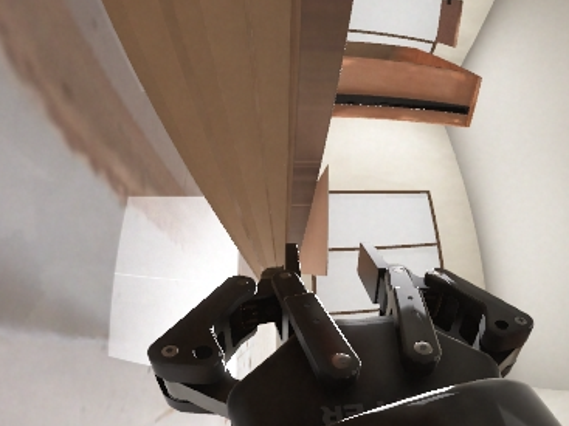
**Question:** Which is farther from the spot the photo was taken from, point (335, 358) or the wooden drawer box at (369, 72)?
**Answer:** The wooden drawer box at (369, 72).

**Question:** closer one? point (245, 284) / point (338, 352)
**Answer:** Point (338, 352).

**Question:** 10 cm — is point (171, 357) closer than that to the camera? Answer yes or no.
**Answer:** Yes.

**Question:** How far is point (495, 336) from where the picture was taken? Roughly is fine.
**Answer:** 7 cm.

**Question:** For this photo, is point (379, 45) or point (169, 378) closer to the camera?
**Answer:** Point (169, 378).

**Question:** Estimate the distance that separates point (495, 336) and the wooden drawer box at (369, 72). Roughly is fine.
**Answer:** 76 cm.

